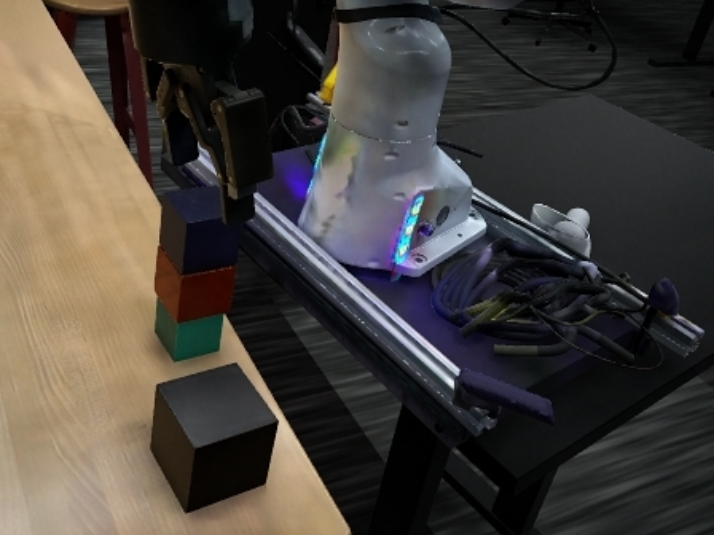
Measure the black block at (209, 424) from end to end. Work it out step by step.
True size ≈ 9.4 cm
Edge pixels: (191, 374), (236, 495)
Size in the image = sqrt((236 - 191)^2 + (495 - 374)^2) = 129 px
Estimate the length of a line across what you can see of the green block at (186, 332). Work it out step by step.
True size ≈ 6.1 cm
Edge pixels: (154, 328), (221, 337)
Size in the image = sqrt((221 - 154)^2 + (337 - 328)^2) = 68 px
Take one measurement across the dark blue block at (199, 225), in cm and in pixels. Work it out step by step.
True size ≈ 6.9 cm
Edge pixels: (194, 188), (206, 270)
Size in the image = sqrt((206 - 194)^2 + (270 - 188)^2) = 83 px
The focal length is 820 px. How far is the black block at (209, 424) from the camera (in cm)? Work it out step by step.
Distance from the camera = focal length * true size / size in the image = 820 * 9.4 / 129 = 59.8 cm
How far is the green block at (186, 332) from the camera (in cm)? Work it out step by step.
Distance from the camera = focal length * true size / size in the image = 820 * 6.1 / 68 = 73.6 cm
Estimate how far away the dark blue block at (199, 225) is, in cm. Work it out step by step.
Distance from the camera = focal length * true size / size in the image = 820 * 6.9 / 83 = 68.2 cm
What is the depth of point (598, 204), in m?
1.130
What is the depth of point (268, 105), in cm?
243.2
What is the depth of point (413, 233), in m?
0.854
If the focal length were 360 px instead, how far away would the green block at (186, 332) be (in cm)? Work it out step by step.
Distance from the camera = focal length * true size / size in the image = 360 * 6.1 / 68 = 32.3 cm
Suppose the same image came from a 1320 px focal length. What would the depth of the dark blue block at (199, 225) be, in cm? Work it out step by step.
Distance from the camera = focal length * true size / size in the image = 1320 * 6.9 / 83 = 109.7 cm
